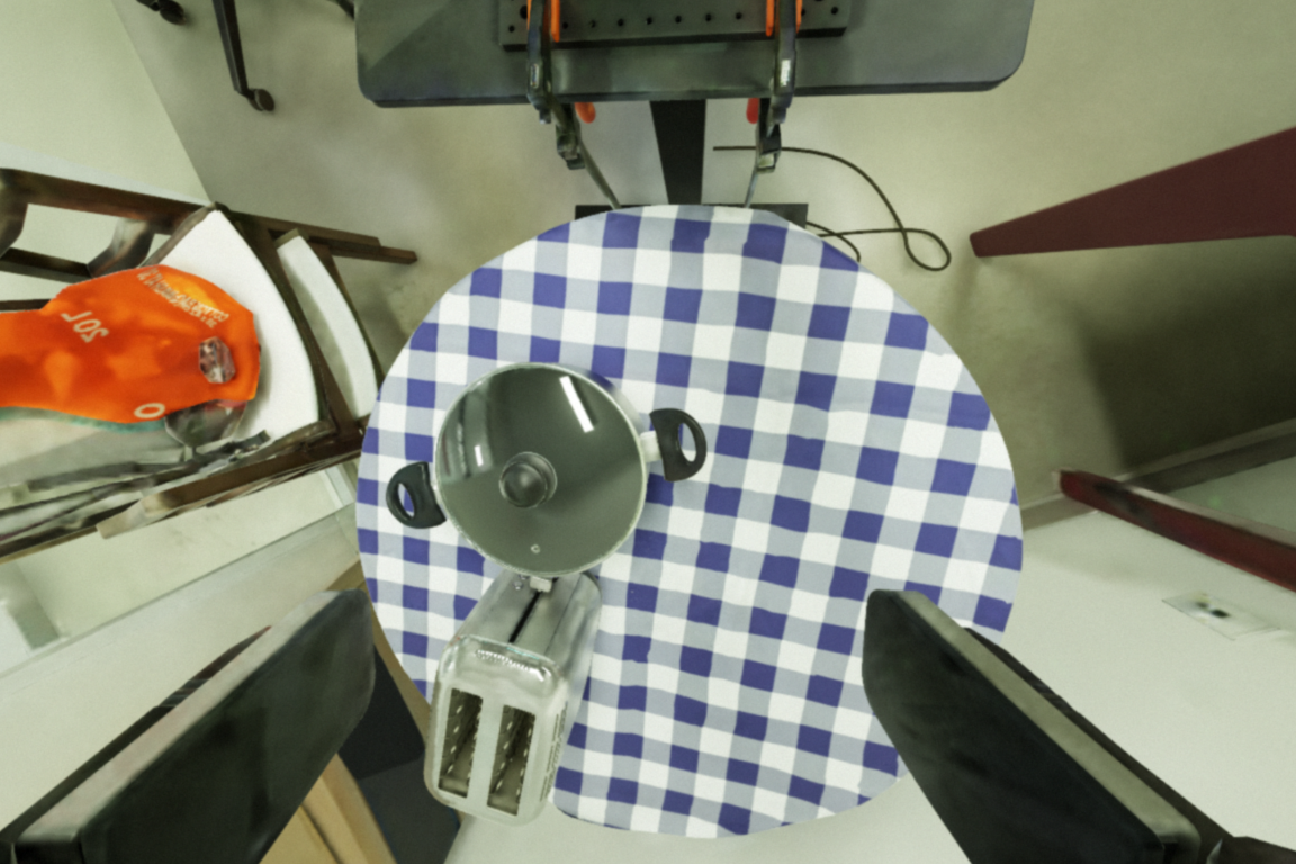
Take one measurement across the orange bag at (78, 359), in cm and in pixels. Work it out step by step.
Physical size: about 23.3 cm
Opposite edges: (66, 285), (89, 417)
Size in the image = sqrt((89 - 66)^2 + (417 - 285)^2) = 134 px
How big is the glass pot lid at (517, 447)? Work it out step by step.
Physical size: about 24.7 cm
Opposite edges: (461, 391), (618, 548)
Size in the image = sqrt((618 - 461)^2 + (548 - 391)^2) = 222 px
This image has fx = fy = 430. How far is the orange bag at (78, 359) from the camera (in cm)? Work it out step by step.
Depth = focal length * physical size / size in the image = 430 * 23.3 / 134 = 74.8 cm
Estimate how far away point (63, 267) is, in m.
0.803
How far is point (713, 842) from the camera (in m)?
0.723
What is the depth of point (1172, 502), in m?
0.881
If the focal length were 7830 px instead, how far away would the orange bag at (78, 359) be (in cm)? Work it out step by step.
Depth = focal length * physical size / size in the image = 7830 * 23.3 / 134 = 1361.5 cm
